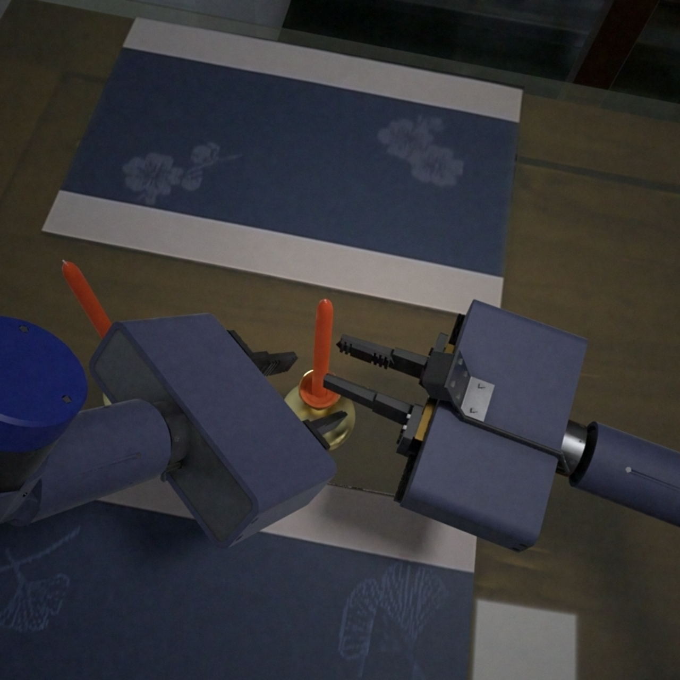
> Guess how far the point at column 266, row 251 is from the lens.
685 mm or so.
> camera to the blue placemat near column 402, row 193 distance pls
Estimated at 722 mm.
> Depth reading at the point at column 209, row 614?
I'd estimate 546 mm.
